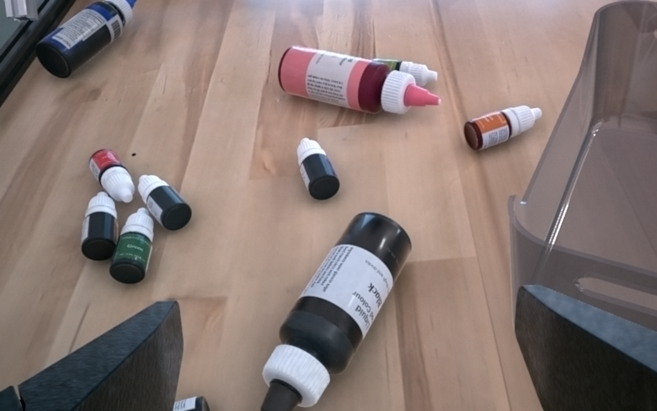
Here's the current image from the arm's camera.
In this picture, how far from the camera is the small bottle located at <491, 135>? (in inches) 14.4
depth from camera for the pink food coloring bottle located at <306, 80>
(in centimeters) 42.1
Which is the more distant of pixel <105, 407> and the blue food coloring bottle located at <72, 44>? blue food coloring bottle located at <72, 44>
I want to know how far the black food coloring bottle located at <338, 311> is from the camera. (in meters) 0.263
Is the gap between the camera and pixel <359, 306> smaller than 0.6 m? yes
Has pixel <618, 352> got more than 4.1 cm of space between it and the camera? yes
